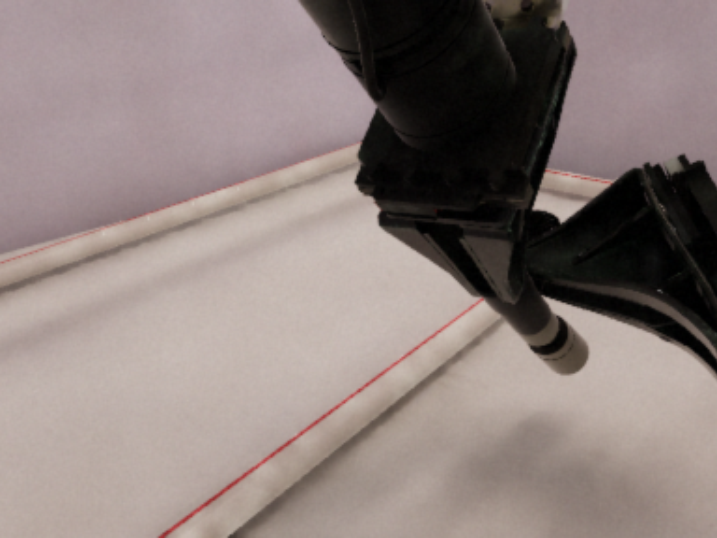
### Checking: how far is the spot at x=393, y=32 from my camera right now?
25.1 cm

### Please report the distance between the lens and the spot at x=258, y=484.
39.8 cm

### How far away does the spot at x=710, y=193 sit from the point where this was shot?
33.7 cm

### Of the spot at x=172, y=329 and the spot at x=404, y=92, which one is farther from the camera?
the spot at x=172, y=329

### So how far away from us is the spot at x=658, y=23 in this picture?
88.4 cm

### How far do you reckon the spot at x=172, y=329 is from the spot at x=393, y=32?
41.4 cm

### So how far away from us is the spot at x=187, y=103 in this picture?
88.4 cm

